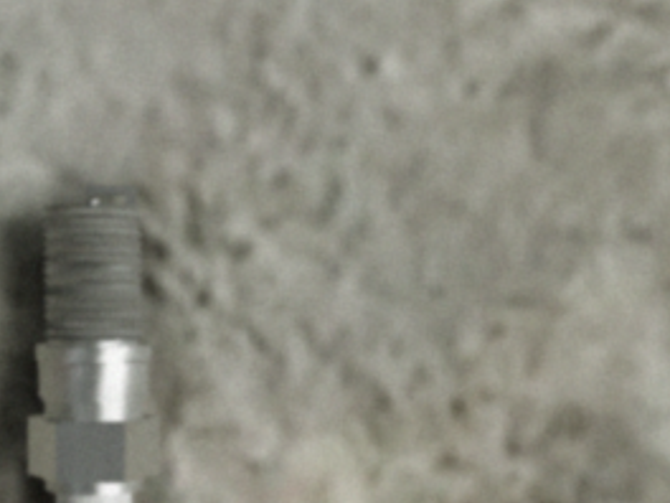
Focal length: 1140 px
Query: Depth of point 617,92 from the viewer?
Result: 0.177 meters.
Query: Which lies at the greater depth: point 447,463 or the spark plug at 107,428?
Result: Point 447,463.
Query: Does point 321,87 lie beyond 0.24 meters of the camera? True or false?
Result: False.
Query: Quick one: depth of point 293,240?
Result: 0.169 meters.
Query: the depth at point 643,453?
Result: 0.176 meters.
